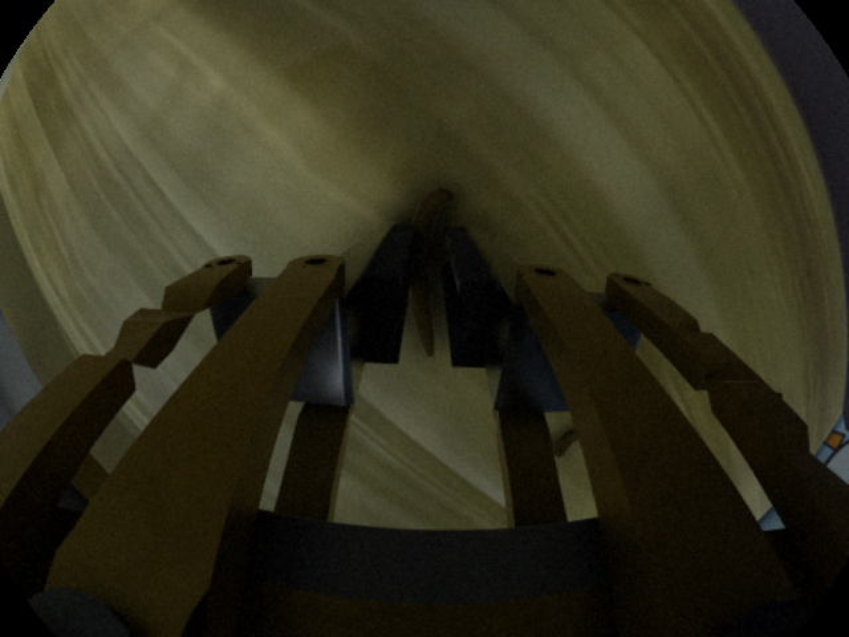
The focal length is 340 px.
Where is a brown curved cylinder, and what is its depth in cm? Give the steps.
Position in the image: (426, 218)
Edges: (417, 334), (435, 189)
Apparent size = √((435 − 417)² + (334 − 189)²) = 146 px
Actual size ≈ 5.7 cm
Distance = focal length × actual size / apparent size = 340 × 5.7 / 146 = 13.3 cm
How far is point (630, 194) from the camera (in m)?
0.128
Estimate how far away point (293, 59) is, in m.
0.112
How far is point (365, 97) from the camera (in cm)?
11.9
